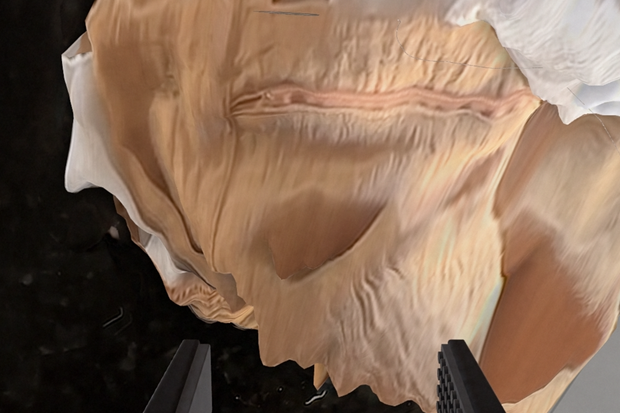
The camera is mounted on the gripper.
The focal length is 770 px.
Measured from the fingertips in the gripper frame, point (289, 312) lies 1.1 cm to the left, 0.1 cm up and 3.4 cm forward.
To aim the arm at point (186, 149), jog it 4.6 cm to the left and 5.1 cm up.
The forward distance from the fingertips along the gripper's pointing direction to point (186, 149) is 5.3 cm.
